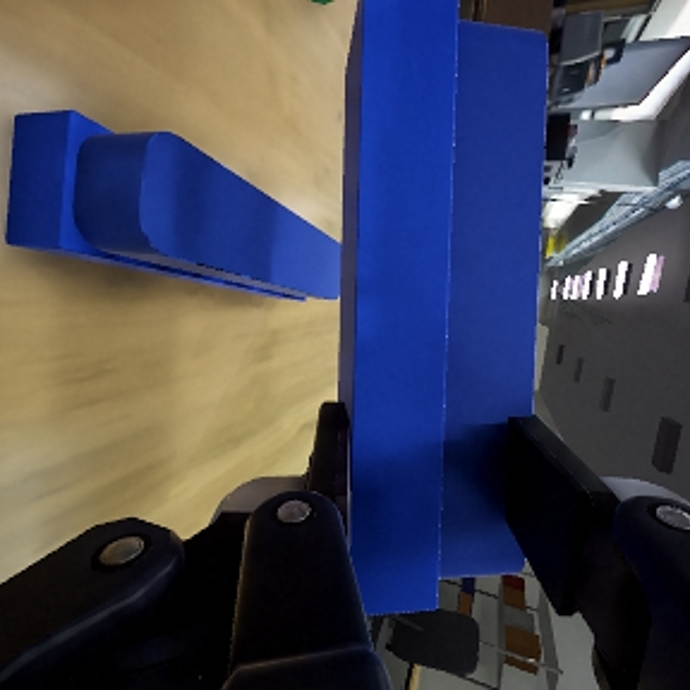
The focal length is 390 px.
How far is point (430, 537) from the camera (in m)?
0.080
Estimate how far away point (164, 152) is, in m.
0.086
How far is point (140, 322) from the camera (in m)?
0.134
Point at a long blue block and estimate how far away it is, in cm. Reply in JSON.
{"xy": [480, 92], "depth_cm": 7.9}
